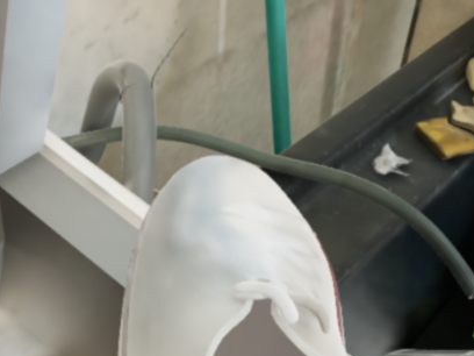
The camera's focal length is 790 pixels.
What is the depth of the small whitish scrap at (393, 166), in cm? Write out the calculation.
True size: about 3.2 cm
Edge pixels: (378, 154), (403, 175)
Size in pixels = sqrt((403 - 378)^2 + (175 - 154)^2) = 33 px
Depth = focal length * true size / size in pixels = 790 * 3.2 / 33 = 76.6 cm
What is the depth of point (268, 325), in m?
0.286
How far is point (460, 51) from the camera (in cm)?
85.8
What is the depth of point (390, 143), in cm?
77.0
